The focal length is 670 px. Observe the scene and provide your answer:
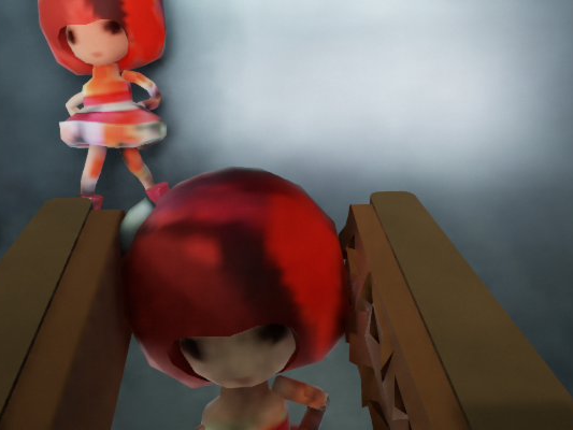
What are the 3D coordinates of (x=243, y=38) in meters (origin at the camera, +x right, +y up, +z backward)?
(-0.008, 0.032, -0.122)

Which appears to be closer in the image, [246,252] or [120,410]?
[246,252]

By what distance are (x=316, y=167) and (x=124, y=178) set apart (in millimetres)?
37

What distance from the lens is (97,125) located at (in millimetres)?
108

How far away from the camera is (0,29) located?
0.398 feet

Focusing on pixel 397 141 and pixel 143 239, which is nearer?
pixel 143 239

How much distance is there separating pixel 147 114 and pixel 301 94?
1.16 inches

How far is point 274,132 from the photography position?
127 millimetres

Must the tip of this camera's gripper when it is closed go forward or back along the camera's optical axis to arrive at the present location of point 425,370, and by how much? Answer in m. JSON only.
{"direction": "back", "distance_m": 0.024}

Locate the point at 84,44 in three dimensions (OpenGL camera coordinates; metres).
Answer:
(-0.032, 0.027, -0.107)

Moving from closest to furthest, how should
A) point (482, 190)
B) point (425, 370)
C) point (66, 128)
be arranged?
1. point (425, 370)
2. point (66, 128)
3. point (482, 190)

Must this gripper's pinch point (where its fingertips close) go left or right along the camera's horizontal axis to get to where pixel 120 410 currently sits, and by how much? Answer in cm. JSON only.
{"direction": "left", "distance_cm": 3.1}

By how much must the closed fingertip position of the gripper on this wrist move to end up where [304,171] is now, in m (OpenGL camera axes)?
(0.009, 0.013, -0.064)

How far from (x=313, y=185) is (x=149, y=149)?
3.2 centimetres

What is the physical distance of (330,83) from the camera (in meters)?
0.124

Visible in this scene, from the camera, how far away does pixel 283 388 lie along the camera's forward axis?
0.063 meters

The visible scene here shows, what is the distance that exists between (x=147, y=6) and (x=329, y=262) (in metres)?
0.068

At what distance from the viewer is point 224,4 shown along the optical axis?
0.395 ft

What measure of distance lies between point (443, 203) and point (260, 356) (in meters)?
0.083

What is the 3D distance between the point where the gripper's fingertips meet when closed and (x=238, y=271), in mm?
12

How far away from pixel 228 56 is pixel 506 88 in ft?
0.171

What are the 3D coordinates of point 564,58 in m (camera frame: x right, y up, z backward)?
(0.051, 0.029, -0.124)

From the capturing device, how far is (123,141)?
0.109m

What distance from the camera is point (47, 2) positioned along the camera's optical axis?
0.106 meters

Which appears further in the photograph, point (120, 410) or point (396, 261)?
point (120, 410)

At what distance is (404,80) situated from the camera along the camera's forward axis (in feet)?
0.408

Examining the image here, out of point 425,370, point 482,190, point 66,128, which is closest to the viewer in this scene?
point 425,370
